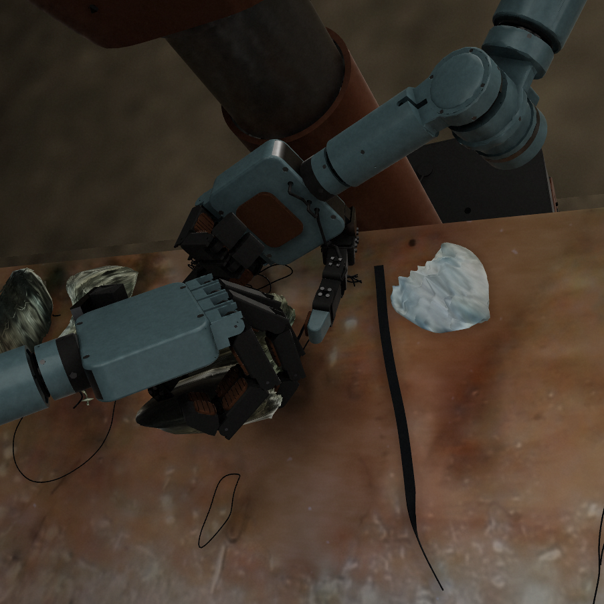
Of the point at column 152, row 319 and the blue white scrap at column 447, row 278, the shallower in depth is the point at column 152, row 319.
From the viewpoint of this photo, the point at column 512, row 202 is 134.6 centimeters away.
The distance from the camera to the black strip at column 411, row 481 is 72.3 centimeters.
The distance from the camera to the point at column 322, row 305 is 71.1 centimeters.
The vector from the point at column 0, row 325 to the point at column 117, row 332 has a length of 44.0 centimeters.
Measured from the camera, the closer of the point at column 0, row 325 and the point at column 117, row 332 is the point at column 117, row 332.
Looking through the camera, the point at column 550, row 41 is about 65.3 centimeters away.
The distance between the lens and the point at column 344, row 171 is 68.5 centimeters.
